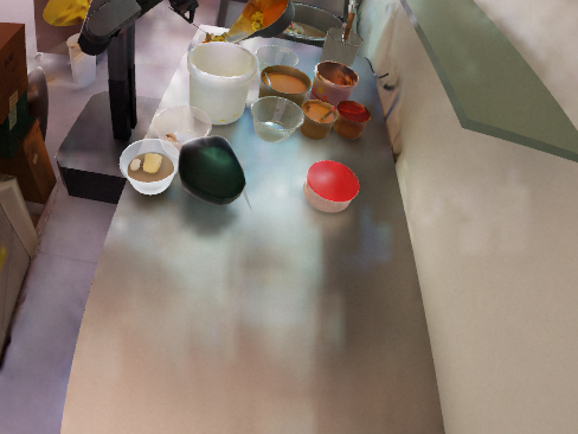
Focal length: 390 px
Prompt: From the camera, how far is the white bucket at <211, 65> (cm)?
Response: about 120.2 centimetres

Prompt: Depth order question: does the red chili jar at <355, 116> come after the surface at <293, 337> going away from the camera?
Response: yes

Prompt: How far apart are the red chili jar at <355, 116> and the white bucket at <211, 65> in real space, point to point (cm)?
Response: about 50.7 centimetres

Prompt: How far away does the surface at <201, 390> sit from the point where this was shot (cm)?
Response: about 71.6 centimetres

